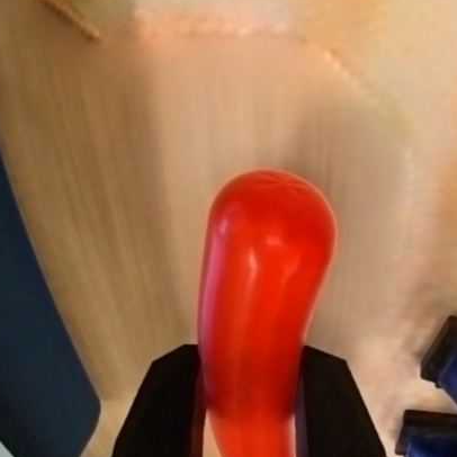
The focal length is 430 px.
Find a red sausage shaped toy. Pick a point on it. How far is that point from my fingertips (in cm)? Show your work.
Where the fingertips would meet: pixel (250, 369), depth ~ 12.0 cm
Red sausage shaped toy: pixel (275, 214), depth ~ 7.6 cm
Ahead = object depth - fingertip depth = 7.6 - 12.0 = -4.4 cm
Right of the fingertips ~ 0.4 cm
Down from the fingertips ~ -3.7 cm
Distance = sqrt(ahead**2 + right**2 + down**2) = sqrt((-4.4)**2 + 0.4**2 + (-3.7)**2) = 5.8 cm
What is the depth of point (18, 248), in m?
0.139
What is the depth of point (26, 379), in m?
0.149
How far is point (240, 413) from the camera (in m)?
0.109
